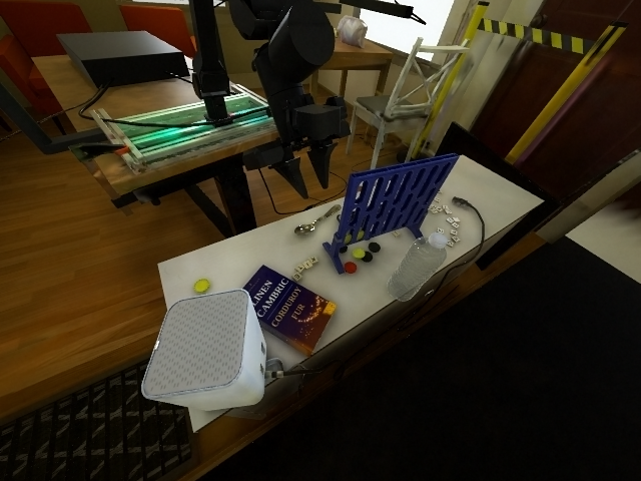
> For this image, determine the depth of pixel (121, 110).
Around 76.5 centimeters
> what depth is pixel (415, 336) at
Around 107.7 centimeters
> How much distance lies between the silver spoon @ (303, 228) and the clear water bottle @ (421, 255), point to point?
Around 32.8 centimeters
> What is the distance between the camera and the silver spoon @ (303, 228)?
Around 62.2 centimeters
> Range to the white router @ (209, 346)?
Around 23.3 centimeters
